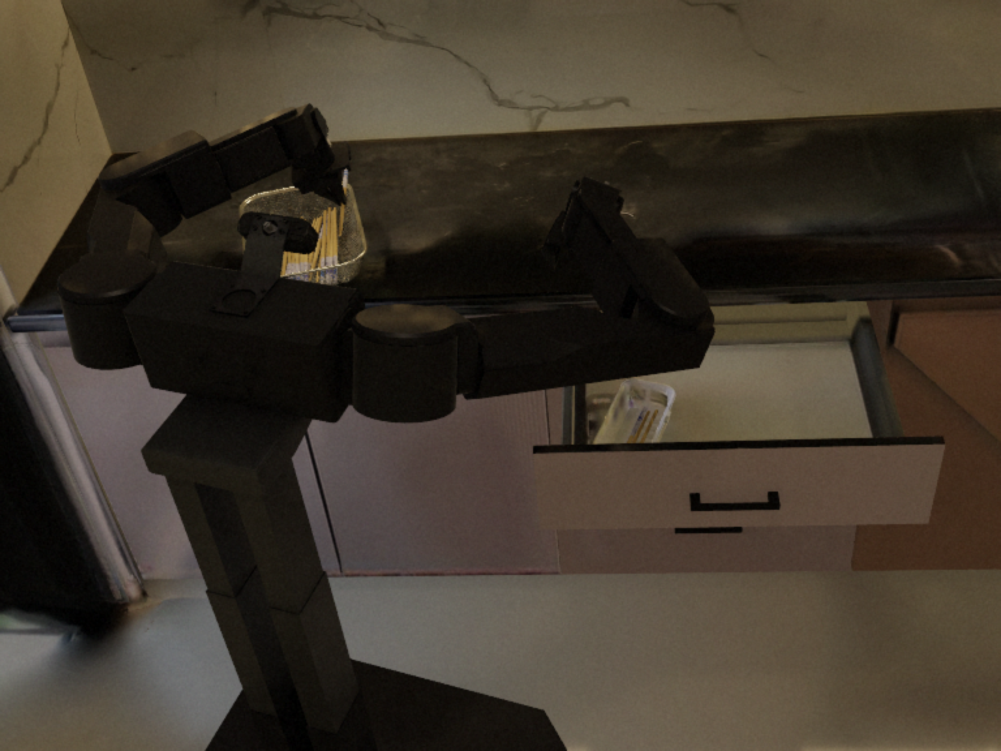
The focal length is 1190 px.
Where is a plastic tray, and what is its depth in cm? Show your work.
Position in the image: (626, 408)
Endpoints: (611, 404), (664, 430)
Apparent size = √((664 − 611)² + (430 − 404)²) = 59 px
Real size ≈ 10.0 cm
Depth = focal length × real size ÷ apparent size = 1190 × 10.0 ÷ 59 = 201.7 cm
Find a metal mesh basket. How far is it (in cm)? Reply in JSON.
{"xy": [359, 237], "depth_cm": 212.3}
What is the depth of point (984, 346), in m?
2.072
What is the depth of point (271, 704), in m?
1.690
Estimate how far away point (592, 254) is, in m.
1.632
